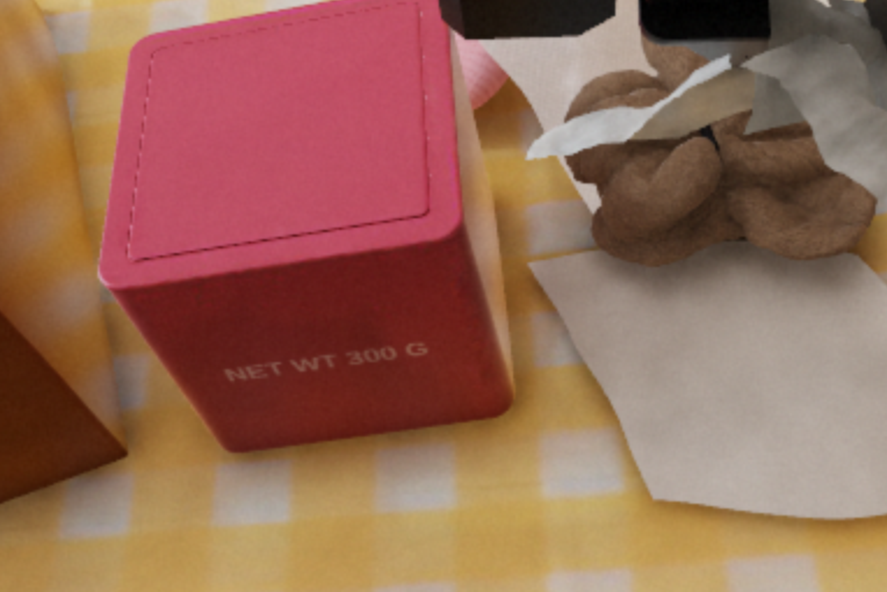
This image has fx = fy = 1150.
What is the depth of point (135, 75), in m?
0.405
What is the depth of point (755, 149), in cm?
42.5
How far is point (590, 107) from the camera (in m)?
0.430
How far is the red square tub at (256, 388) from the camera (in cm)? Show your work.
Physical size ≈ 13.5 cm
Edge pixels: (205, 427), (494, 208)
Apparent size = √((494 − 205)² + (427 − 208)²) = 363 px
Depth = focal length × physical size / apparent size = 1150 × 13.5 / 363 = 42.8 cm
